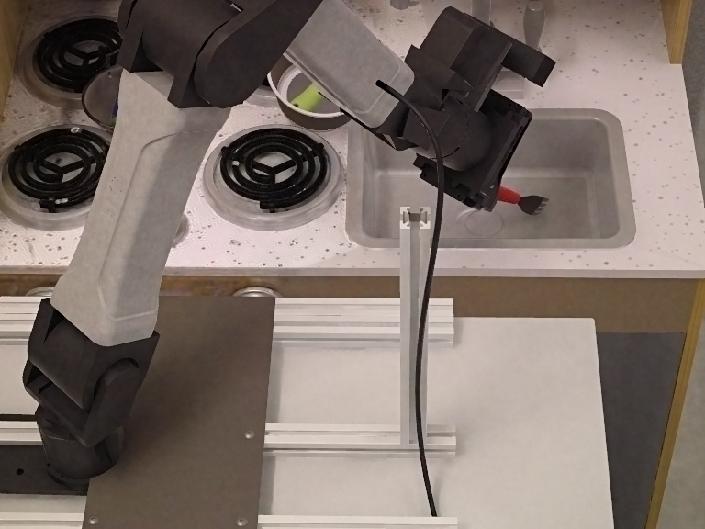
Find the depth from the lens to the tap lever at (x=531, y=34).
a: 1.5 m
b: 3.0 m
a
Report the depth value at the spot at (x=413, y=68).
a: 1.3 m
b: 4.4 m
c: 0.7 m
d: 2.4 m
a
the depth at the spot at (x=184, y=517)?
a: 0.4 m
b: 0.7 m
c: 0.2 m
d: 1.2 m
d
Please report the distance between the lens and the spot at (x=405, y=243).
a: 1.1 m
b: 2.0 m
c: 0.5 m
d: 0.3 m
a
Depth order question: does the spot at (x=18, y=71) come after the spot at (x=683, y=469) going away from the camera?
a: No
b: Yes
a
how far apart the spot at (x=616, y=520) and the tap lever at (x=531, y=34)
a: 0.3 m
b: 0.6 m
b
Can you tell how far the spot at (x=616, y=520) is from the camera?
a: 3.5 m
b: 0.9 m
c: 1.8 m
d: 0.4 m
c
